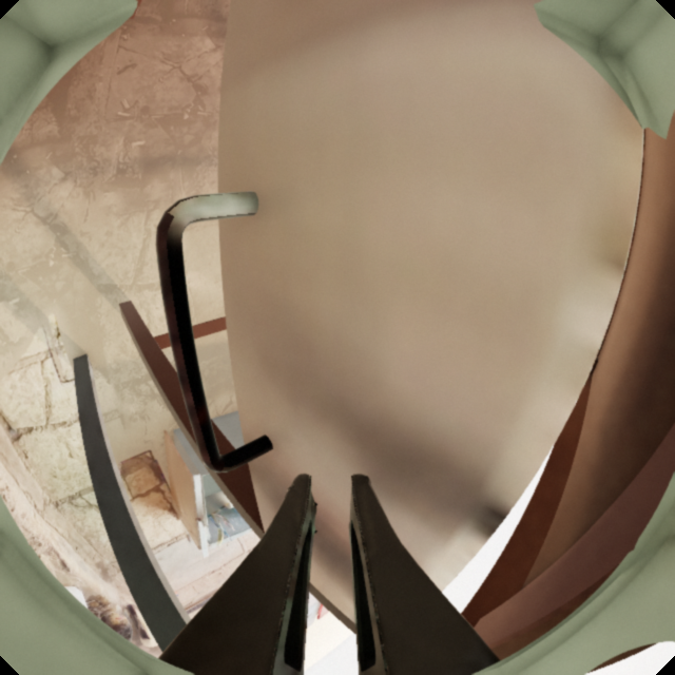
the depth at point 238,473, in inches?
Depth: 11.9 in.

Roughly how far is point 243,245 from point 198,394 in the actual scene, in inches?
My estimate is 2.2 in.

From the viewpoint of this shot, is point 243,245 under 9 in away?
Yes

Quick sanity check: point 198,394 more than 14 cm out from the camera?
No

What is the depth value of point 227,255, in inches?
It's about 4.8 in away.

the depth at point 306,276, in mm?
It's 87 mm away.

